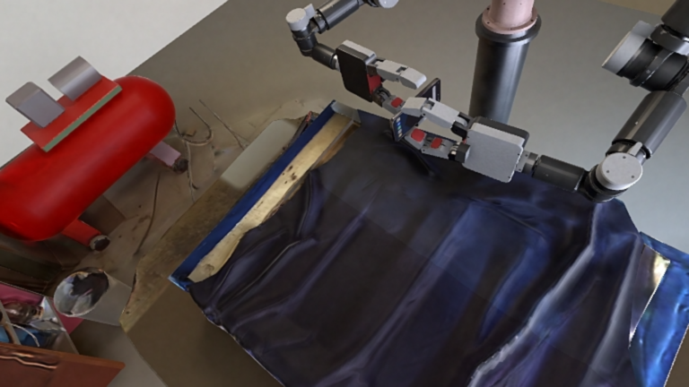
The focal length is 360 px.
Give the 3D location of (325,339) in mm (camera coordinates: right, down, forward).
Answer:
(-45, 342, 854)

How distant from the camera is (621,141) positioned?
66.4 cm

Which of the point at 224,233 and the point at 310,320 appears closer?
the point at 310,320

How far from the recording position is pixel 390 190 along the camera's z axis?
103.0cm

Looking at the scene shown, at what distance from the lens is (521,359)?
29.79 inches

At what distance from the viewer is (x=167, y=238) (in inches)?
54.12

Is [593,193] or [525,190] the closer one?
[593,193]

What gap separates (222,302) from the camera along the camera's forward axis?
92.3 centimetres

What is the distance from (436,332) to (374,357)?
0.489 feet

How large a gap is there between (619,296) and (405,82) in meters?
0.64

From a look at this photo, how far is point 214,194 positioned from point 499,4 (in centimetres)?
114.8

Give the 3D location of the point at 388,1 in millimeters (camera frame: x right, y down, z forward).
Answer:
(121, -524, 993)

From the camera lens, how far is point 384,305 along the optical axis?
2.827 feet

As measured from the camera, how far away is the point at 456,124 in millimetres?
766

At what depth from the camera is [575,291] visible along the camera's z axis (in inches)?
31.66

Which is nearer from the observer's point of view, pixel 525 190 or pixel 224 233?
pixel 525 190

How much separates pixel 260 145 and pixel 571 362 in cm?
125.5
